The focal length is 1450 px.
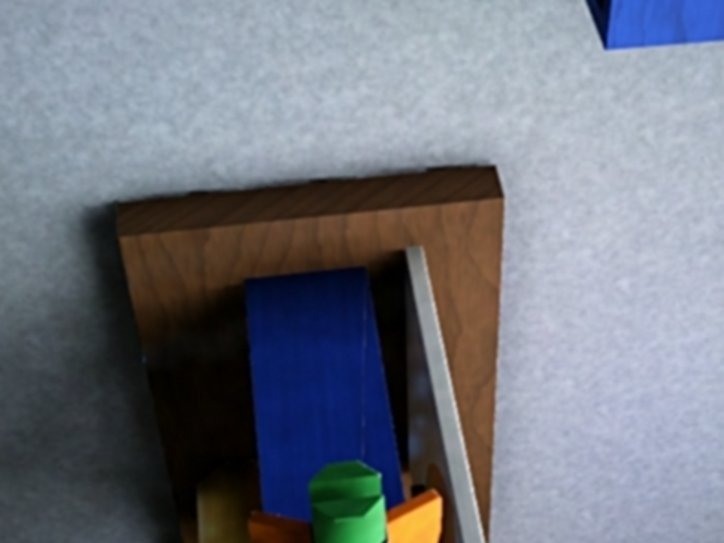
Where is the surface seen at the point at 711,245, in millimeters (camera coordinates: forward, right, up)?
(361, 88, 7)

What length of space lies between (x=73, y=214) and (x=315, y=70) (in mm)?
66

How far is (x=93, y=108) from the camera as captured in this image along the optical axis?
310mm

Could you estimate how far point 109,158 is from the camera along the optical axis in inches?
12.61

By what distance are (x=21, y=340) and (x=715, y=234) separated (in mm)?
173

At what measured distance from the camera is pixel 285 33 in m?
0.30

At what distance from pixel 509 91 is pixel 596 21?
0.07m

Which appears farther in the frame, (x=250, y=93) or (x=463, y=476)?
(x=250, y=93)

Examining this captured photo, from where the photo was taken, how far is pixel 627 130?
1.087 feet

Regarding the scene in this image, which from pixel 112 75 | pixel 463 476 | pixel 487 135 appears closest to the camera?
pixel 463 476

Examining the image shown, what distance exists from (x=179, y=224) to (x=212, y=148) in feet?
0.06

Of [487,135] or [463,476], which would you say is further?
[487,135]

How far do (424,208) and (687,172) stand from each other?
0.220 ft

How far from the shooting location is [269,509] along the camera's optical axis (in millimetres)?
286

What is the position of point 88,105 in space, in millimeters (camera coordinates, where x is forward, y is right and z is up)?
(309, -58, 35)

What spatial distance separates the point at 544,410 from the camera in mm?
399

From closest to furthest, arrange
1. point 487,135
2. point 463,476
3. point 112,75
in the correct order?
point 463,476 → point 112,75 → point 487,135

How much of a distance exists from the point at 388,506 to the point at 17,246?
111 millimetres

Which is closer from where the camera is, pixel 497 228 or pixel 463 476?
pixel 463 476

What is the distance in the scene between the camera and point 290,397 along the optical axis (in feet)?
1.00

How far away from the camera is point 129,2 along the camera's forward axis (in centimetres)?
29.3

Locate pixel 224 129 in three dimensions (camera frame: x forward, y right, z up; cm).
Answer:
(31.8, -3.0, 3.1)

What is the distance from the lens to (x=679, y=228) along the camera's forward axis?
14.00 inches
